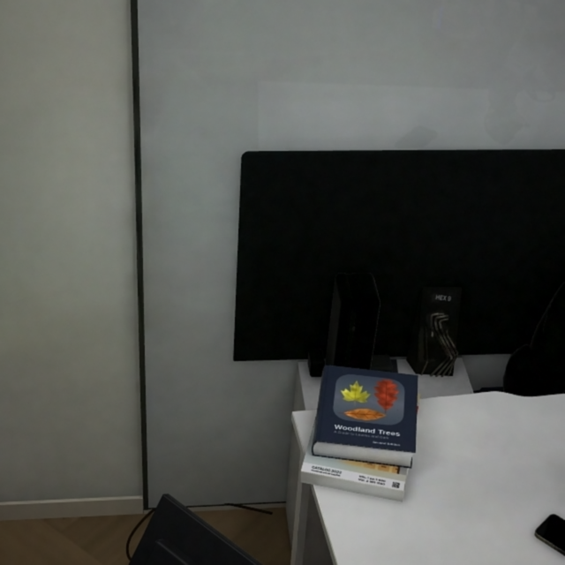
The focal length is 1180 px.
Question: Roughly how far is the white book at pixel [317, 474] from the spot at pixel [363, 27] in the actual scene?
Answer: 0.92 m.

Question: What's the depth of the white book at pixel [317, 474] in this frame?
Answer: 2.39 m.

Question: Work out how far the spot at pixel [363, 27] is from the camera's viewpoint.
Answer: 2.44 m.

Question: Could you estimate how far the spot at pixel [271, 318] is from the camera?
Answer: 2.88 m.

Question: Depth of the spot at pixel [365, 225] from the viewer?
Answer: 2.74 m.

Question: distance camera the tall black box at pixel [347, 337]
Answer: 2.77 m.

